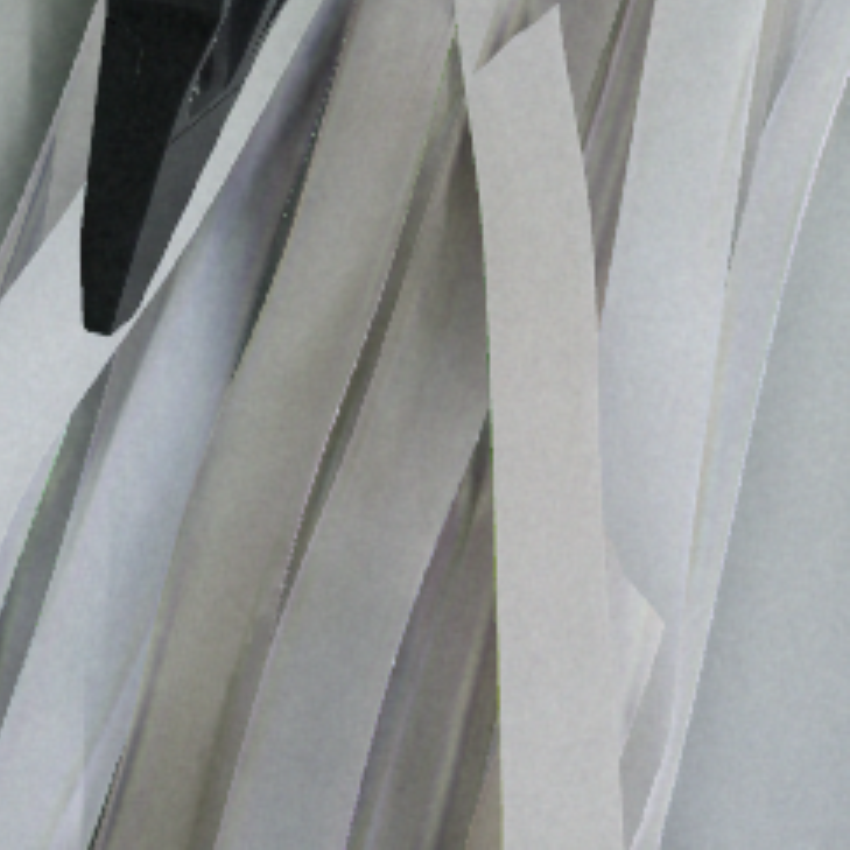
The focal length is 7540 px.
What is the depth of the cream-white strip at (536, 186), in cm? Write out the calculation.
True span ~ 1.6 cm
Opposite edges: (479, 190), (587, 184)
Span in pixels = sqrt((587 - 479)**2 + (190 - 184)**2) = 108 px
Distance = focal length * true span / span in pixels = 7540 * 1.6 / 108 = 111.7 cm
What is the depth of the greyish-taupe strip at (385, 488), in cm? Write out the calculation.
True span ~ 1.8 cm
Opposite edges: (336, 473), (451, 510)
Span in pixels = sqrt((451 - 336)**2 + (510 - 473)**2) = 121 px
Distance = focal length * true span / span in pixels = 7540 * 1.8 / 121 = 112.2 cm
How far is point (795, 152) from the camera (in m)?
1.12
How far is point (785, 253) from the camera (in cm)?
110.6
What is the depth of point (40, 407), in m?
1.08
